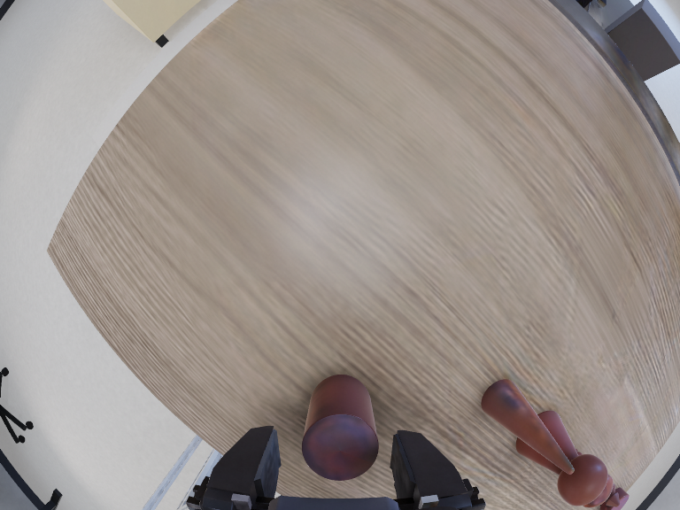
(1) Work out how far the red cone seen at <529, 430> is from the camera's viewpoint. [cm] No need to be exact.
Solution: The camera is 11 cm from the red cone seen at <529, 430>.
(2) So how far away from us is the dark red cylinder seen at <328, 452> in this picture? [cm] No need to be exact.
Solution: The camera is 11 cm from the dark red cylinder seen at <328, 452>.
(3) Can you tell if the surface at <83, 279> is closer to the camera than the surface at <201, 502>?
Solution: no
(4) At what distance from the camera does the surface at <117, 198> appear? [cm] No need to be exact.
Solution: Roughly 14 cm.
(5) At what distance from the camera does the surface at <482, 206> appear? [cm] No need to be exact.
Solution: Close to 14 cm.
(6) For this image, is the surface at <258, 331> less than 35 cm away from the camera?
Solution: yes
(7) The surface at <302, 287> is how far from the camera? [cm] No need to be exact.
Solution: Depth: 15 cm.
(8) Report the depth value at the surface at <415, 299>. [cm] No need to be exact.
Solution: Estimated at 15 cm.
